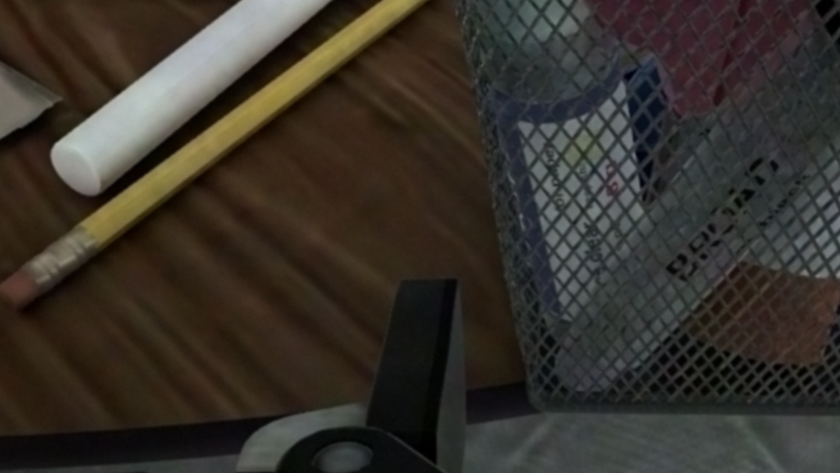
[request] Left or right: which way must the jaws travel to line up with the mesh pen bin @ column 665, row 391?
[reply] left
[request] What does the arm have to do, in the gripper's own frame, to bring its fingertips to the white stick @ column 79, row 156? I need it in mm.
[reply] left: 135, down: 18, forward: 113
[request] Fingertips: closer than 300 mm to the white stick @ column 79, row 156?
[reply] Yes.
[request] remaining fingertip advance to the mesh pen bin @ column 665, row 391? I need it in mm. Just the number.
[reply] 50
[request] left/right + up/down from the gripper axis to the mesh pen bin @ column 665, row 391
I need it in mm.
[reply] left: 12, down: 41
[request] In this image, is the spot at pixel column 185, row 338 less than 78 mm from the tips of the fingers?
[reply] No.
